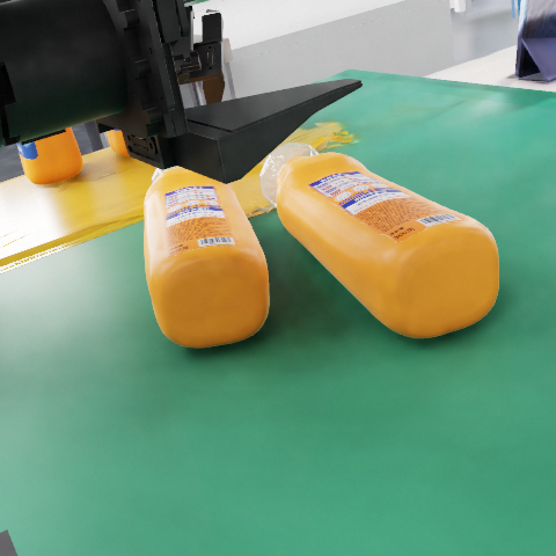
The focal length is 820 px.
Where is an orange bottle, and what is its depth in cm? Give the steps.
Pixel: (204, 300)
Edges: (144, 265), (260, 245)
Span in the image = √((260 − 144)² + (265 − 245)²) = 118 px
Real span ≈ 8.1 cm
Depth = focal length × real span / span in the image = 820 × 8.1 / 118 = 56.3 cm
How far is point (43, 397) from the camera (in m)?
0.555
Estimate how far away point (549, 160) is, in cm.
76.4
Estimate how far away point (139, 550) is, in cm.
40.2
